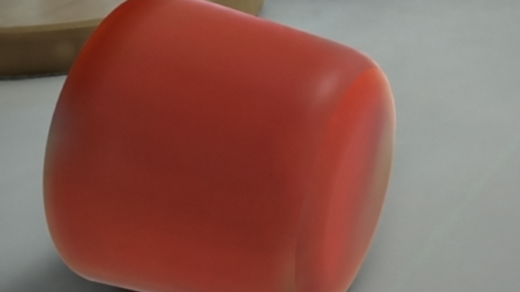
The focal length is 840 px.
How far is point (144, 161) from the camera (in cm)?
13.2
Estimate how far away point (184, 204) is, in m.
0.131
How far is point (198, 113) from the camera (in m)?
0.131
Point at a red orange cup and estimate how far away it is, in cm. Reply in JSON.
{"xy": [200, 133], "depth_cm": 13.0}
